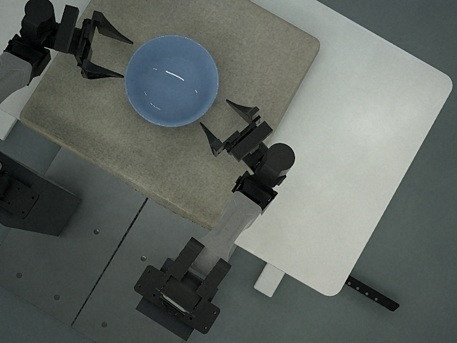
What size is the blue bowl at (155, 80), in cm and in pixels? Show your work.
Real span ~ 20.0 cm
Edges: (138, 47), (204, 113)
Span in pixels = sqrt((204 - 138)**2 + (113 - 47)**2) = 93 px
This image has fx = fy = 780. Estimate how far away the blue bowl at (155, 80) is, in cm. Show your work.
Depth = focal length * real span / span in pixels = 780 * 20.0 / 93 = 167.7 cm
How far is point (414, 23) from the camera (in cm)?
262.1
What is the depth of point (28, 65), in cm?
154.9
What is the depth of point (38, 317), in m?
2.466
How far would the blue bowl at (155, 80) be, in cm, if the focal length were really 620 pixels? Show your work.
Depth = focal length * real span / span in pixels = 620 * 20.0 / 93 = 133.3 cm
